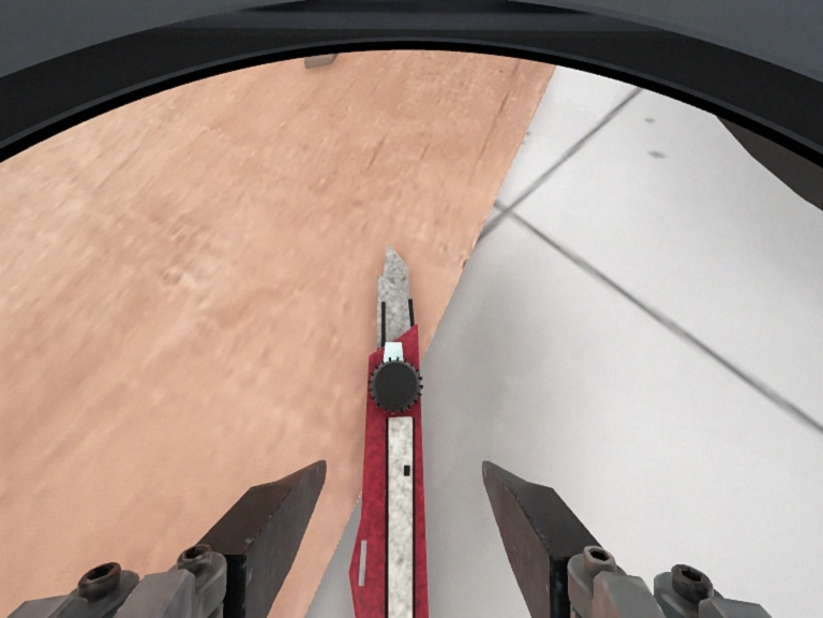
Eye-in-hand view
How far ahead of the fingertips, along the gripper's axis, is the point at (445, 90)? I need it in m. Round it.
0.13 m forward.

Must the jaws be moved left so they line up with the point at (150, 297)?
yes

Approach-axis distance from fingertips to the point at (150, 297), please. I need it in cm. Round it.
Something like 6 cm.

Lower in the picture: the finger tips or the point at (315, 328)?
The finger tips are lower in the picture.

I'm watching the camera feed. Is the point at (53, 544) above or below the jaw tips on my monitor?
The point at (53, 544) appears below the jaw tips in the image.

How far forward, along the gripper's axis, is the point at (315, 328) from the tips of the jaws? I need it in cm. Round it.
Roughly 6 cm ahead of the tips.

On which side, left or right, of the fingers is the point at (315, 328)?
Should be left.

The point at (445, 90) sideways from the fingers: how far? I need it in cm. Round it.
That's 3 cm to the right.

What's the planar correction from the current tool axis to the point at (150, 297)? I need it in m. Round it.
You'd move 0.15 m to the left and 0.07 m up.

